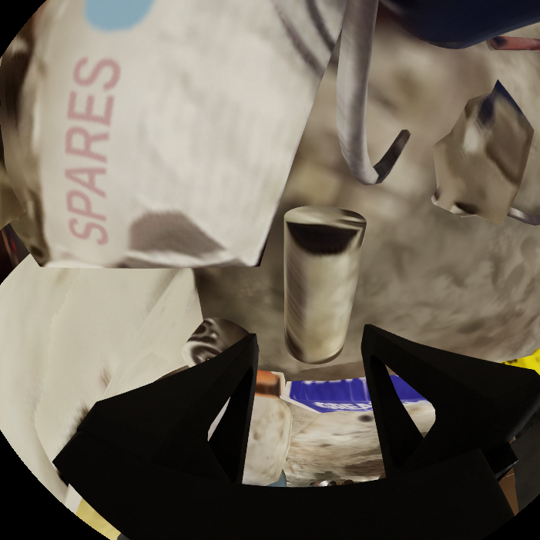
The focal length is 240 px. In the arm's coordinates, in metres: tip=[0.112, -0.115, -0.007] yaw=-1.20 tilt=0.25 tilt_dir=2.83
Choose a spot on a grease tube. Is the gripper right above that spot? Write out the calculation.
Grease tube: pixel (298, 391)
Going straight down, the gripper lands at: (317, 299)
Gap right in the image ≈ -0.007 m
Gap up in the image ≈ -0.075 m
Image right, in the arm's axes = (cos(yaw), sin(yaw)) = (cos(-1.20), sin(-1.20)) = (0.362, -0.932)
Image up, in the arm's axes = (-sin(yaw), cos(yaw)) = (0.932, 0.362)
Move = gap right × image right + gap up × image up = -0.007 × (0.362, -0.932) + (-0.075) × (0.932, 0.362) = (-0.072, -0.021) m
New position = tip + move = (0.112, -0.115) + (-0.072, -0.021) = (0.040, -0.136) m
Distance to move = √((-0.072)² + (-0.021)²) = 0.075 m
Lined up (within 0.02 m)? 0.075 ≥ 0.02, so no
